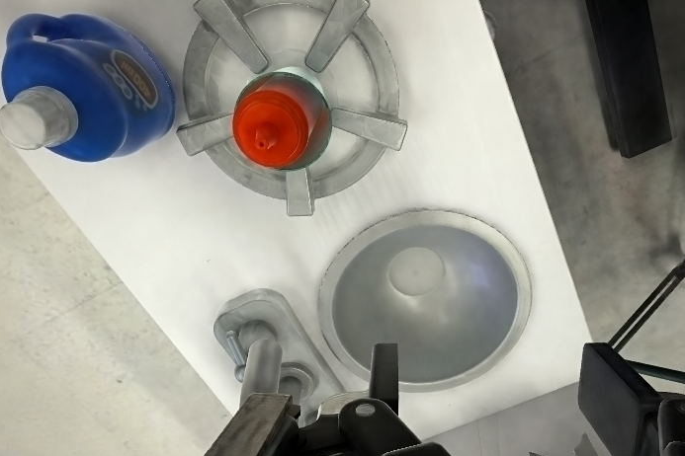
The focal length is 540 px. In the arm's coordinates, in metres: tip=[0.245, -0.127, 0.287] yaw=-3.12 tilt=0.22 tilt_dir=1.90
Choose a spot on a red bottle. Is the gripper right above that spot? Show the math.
Red bottle: at (267, 120)
Where the gripper would land: (410, 160)
Gap right in the picture ≈ -0.076 m
Gap up in the picture ≈ 0.053 m
Picture right, in the arm's axes = (cos(yaw), sin(yaw)) = (cos(-3.12), sin(-3.12)) = (-1.000, -0.022)
Picture up, in the arm's axes = (-sin(yaw), cos(yaw)) = (0.022, -1.000)
Move = gap right × picture right + gap up × picture up = -0.076 × (-1.000, -0.022) + 0.053 × (0.022, -1.000) = (0.077, -0.051) m
New position = tip + move = (0.245, -0.127) + (0.077, -0.051) = (0.322, -0.178) m
Distance to move = √(0.077² + (-0.051)²) = 0.092 m
Lined up (within 0.02 m)? 0.092 ≥ 0.02, so no
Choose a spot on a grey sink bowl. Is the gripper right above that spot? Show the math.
Grey sink bowl: at (474, 314)
Where the gripper would land: (410, 160)
Gap right in the picture ≈ 0.062 m
Gap up in the picture ≈ -0.147 m
Picture right, in the arm's axes = (cos(yaw), sin(yaw)) = (cos(-3.12), sin(-3.12)) = (-1.000, -0.022)
Picture up, in the arm's axes = (-sin(yaw), cos(yaw)) = (0.022, -1.000)
Move = gap right × picture right + gap up × picture up = 0.062 × (-1.000, -0.022) + (-0.147) × (0.022, -1.000) = (-0.065, 0.146) m
New position = tip + move = (0.245, -0.127) + (-0.065, 0.146) = (0.180, 0.019) m
Distance to move = √((-0.065)² + 0.146²) = 0.160 m
Lined up (within 0.02 m)? 0.160 ≥ 0.02, so no
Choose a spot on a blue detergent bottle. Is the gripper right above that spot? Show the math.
Blue detergent bottle: at (128, 112)
Where the gripper would land: (410, 160)
Gap right in the picture ≈ -0.148 m
Gap up in the picture ≈ 0.051 m
Picture right, in the arm's axes = (cos(yaw), sin(yaw)) = (cos(-3.12), sin(-3.12)) = (-1.000, -0.022)
Picture up, in the arm's axes = (-sin(yaw), cos(yaw)) = (0.022, -1.000)
Move = gap right × picture right + gap up × picture up = -0.148 × (-1.000, -0.022) + 0.051 × (0.022, -1.000) = (0.149, -0.048) m
New position = tip + move = (0.245, -0.127) + (0.149, -0.048) = (0.394, -0.175) m
Distance to move = √(0.149² + (-0.048)²) = 0.157 m
Lined up (within 0.02 m)? 0.157 ≥ 0.02, so no
